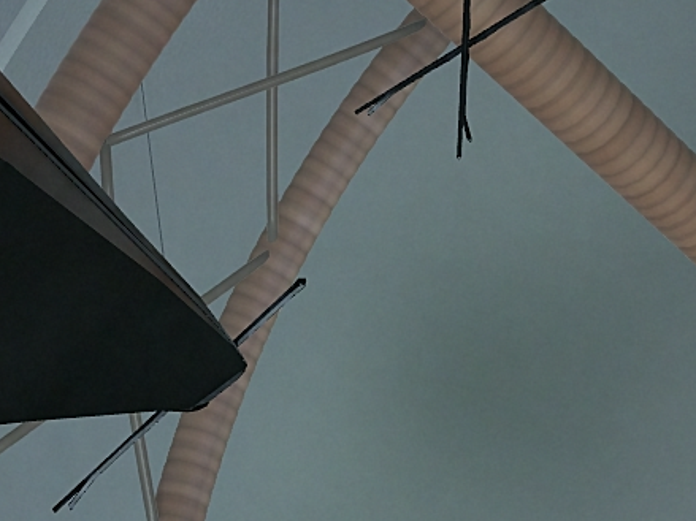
From where the camera sits, does the spot at pixel (83, 225) lie nearer than the thin black wire near (465, 57)? Format: JSON
Answer:
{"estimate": true}
Please report the distance between the lens and the spot at pixel (37, 401). Answer in millimeters. Format: JSON
Answer:
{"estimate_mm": 247}
what depth is the spot at pixel (8, 141) at
Answer in millimeters. Format: JSON
Answer:
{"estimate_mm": 215}
Need depth of the spot at pixel (458, 53) from the camera. Answer in millimeters. Format: JSON
Answer:
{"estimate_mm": 310}
distance camera the spot at pixel (73, 368)
Answer in millimeters. Format: JSON
Answer:
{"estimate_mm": 246}
What distance is the spot at pixel (108, 401) from the camera at in millimeters? Format: JSON
Answer:
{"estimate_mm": 255}
Distance of the spot at pixel (221, 382) from the lens in millimeters? Format: JSON
Answer:
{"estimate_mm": 264}
